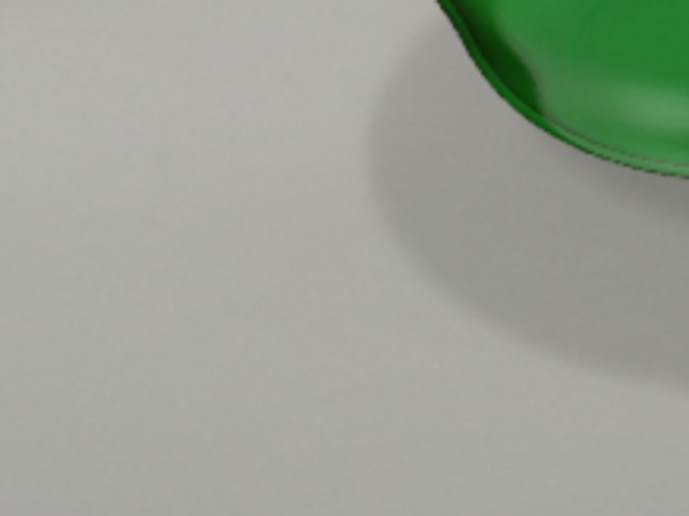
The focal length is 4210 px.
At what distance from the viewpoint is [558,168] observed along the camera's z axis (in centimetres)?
81.3

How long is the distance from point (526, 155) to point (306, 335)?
6.8cm

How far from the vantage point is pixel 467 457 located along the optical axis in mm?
746

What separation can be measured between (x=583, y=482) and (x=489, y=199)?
0.278 feet

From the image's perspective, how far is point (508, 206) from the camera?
2.639 ft

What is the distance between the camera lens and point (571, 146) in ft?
2.686

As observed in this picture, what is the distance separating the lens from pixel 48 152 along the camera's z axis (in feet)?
2.706

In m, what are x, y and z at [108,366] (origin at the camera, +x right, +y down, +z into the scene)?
(-0.043, 0.020, 0.771)

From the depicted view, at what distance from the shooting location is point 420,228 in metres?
0.800

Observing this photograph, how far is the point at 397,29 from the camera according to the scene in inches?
33.58

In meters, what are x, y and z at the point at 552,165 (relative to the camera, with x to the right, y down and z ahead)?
(0.040, -0.018, 0.814)

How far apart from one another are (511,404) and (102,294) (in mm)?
84

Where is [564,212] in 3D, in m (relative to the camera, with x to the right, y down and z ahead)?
(0.042, -0.009, 0.802)

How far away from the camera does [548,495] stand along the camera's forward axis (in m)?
0.737

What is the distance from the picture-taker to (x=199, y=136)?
32.54 inches
